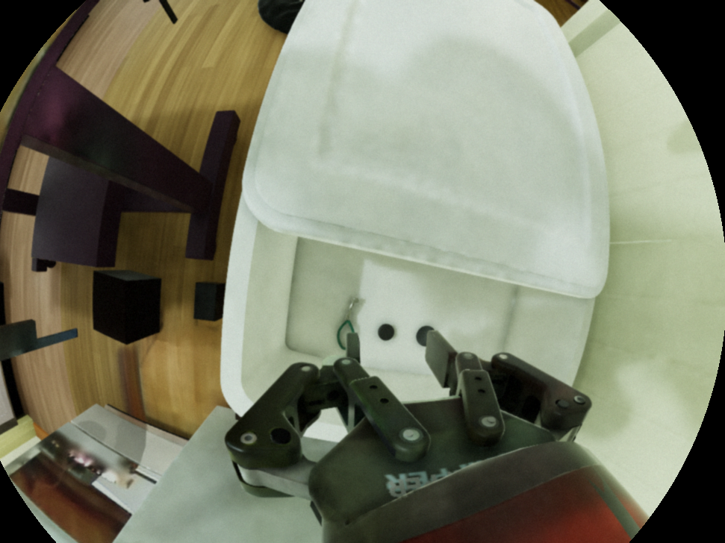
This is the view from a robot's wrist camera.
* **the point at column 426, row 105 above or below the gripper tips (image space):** Above
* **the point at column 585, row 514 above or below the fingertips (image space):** Below
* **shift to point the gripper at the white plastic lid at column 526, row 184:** Right: 14.5cm, up: 12.6cm
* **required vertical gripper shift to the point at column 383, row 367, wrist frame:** Down: 10.8cm
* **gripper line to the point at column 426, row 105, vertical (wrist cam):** Up: 19.0cm
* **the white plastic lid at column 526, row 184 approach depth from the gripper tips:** 6.0cm
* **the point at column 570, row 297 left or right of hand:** Right
